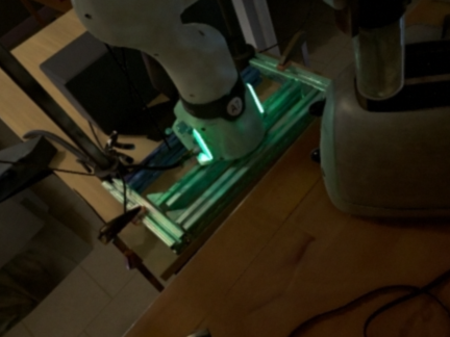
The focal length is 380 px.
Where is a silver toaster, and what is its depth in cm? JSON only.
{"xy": [406, 156], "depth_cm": 43.1}
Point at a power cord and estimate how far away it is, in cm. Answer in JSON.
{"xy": [421, 290], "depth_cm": 47.1}
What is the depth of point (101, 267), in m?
1.730
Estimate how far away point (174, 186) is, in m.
0.803
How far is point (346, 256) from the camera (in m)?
0.531
